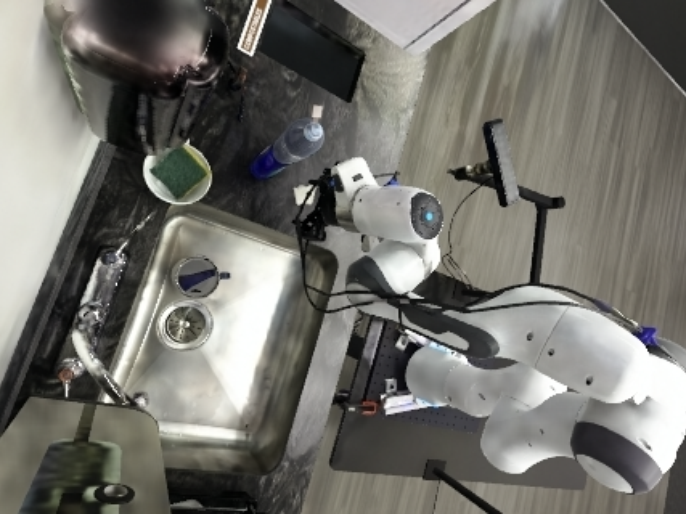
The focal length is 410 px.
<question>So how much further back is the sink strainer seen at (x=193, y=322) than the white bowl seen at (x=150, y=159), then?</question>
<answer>0.233 m.</answer>
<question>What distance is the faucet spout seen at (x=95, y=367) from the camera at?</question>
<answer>0.512 m.</answer>
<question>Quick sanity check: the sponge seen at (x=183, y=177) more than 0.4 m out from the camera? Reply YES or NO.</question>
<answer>YES.</answer>
